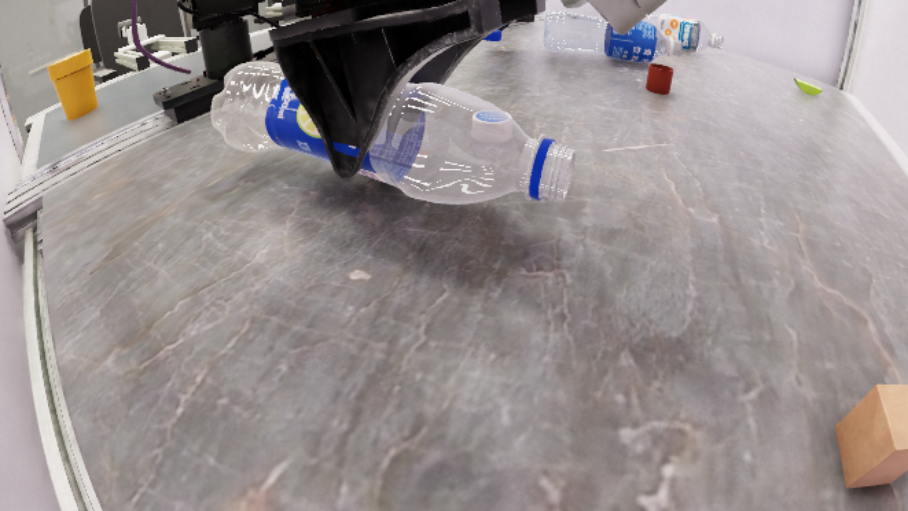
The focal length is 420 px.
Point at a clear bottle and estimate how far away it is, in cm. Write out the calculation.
Pixel: (484, 154)
Endpoints: (452, 204), (497, 107)
Apparent size = √((497 - 452)² + (204 - 107)²) = 107 px
Physical size ≈ 5.1 cm
Depth = focal length × physical size / apparent size = 420 × 5.1 / 107 = 20.0 cm
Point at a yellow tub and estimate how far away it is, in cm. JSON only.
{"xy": [72, 76], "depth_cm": 39.7}
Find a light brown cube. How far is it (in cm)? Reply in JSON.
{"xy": [886, 418], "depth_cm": 7.4}
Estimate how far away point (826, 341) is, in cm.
13.7
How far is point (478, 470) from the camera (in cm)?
10.9
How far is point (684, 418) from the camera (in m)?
0.12
